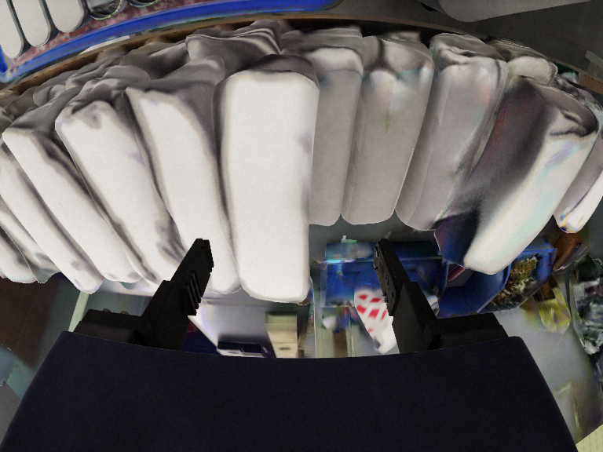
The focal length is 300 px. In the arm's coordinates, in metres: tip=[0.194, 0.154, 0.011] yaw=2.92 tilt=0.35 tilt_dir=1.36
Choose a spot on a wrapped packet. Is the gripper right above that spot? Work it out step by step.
Wrapped packet: at (250, 154)
Going straight down, the gripper lands at: (292, 190)
Gap right in the picture ~ -0.023 m
Gap up in the picture ~ 0.025 m
Picture right, in the arm's axes = (cos(yaw), sin(yaw)) = (cos(2.92), sin(2.92)) = (-0.976, 0.220)
Picture up, in the arm's axes = (-sin(yaw), cos(yaw)) = (-0.220, -0.976)
Move = gap right * picture right + gap up * picture up = -0.023 * (-0.976, 0.220) + 0.025 * (-0.220, -0.976) = (0.017, -0.029) m
Goal = tip + move = (0.194, 0.154) + (0.017, -0.029) = (0.211, 0.125) m
Distance to move = sqrt(0.017**2 + (-0.029)**2) = 0.034 m
Lined up (within 0.02 m)? 0.034 >= 0.02, so no
